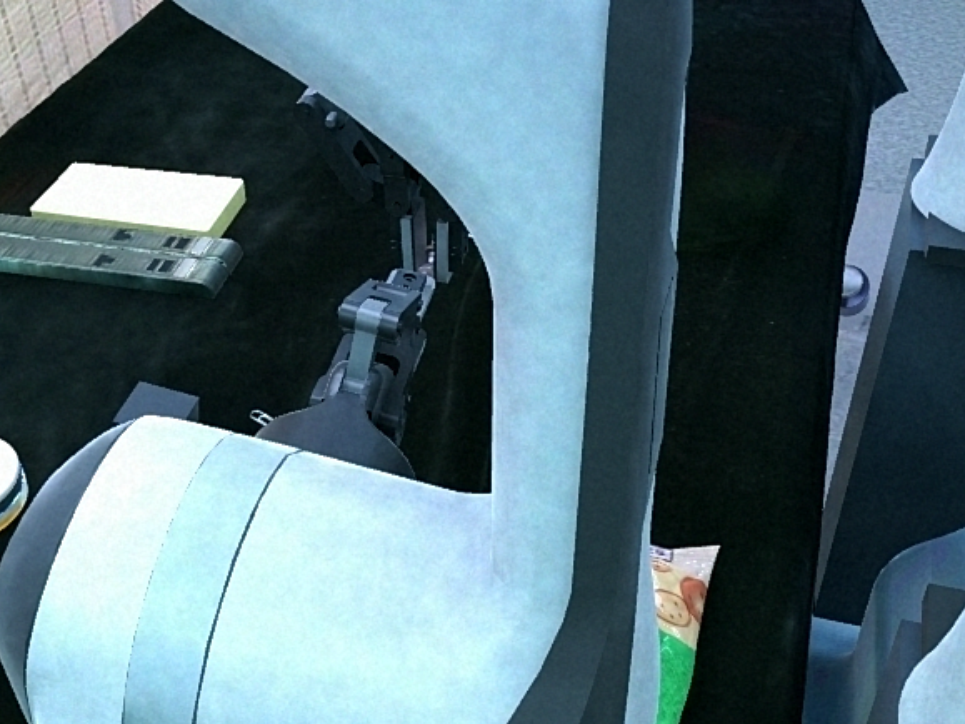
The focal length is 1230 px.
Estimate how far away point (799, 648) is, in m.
0.631
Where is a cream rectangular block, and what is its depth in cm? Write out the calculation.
Location: (137, 189)
Edges: (46, 190), (239, 209)
Apparent size = √((239 − 46)² + (209 − 190)²) = 194 px
Physical size ≈ 15.7 cm
Depth = focal length × physical size / apparent size = 1230 × 15.7 / 194 = 99.5 cm
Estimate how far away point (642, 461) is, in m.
0.265
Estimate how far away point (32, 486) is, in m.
0.744
